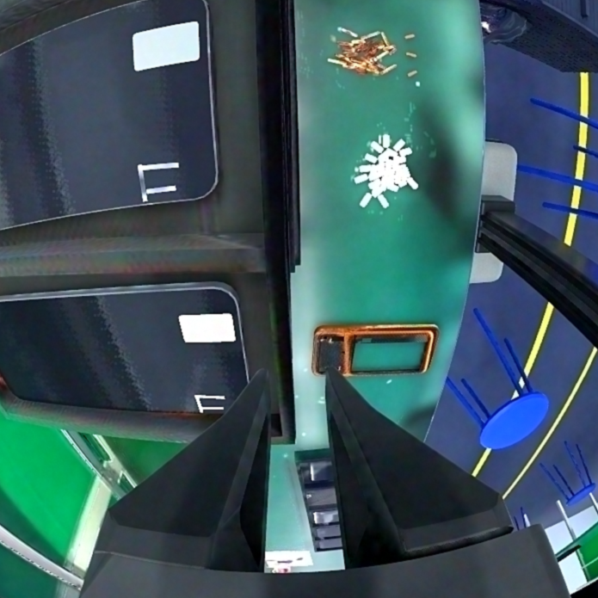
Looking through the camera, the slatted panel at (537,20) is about 277 mm away.
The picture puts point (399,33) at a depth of 250 mm.
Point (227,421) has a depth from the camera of 74 mm.
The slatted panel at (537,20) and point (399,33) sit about 277 mm from each other.
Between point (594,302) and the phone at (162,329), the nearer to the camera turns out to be the phone at (162,329).
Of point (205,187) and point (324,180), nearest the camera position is point (205,187).
